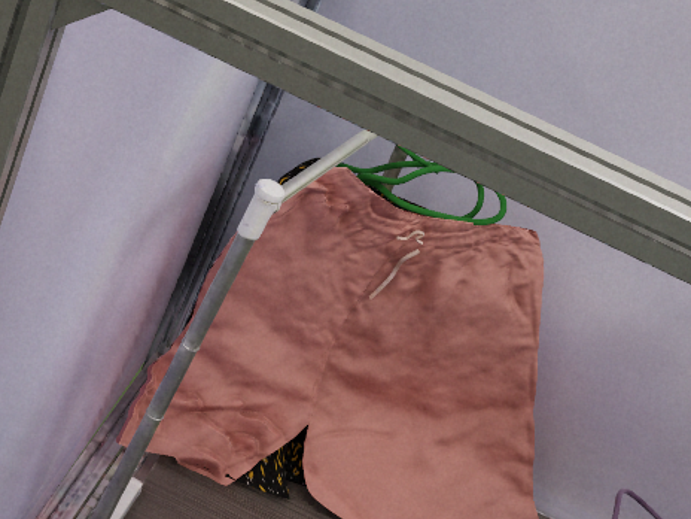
Estimate the camera's range to the green clothes hanger at pixel (428, 169).
From the look of it, the green clothes hanger at pixel (428, 169) is 1.96 m from the camera.
What's the camera's distance to the spot at pixel (282, 209)?
Along the camera's viewing axis, the spot at pixel (282, 209) is 1.99 m out.
what is distance of the spot at pixel (234, 424) to the camera
The depth at the spot at pixel (234, 424) is 2.19 m.
Where along the depth axis is the spot at pixel (353, 84), counting from the camera?
From the look of it, the spot at pixel (353, 84) is 1.00 m from the camera.
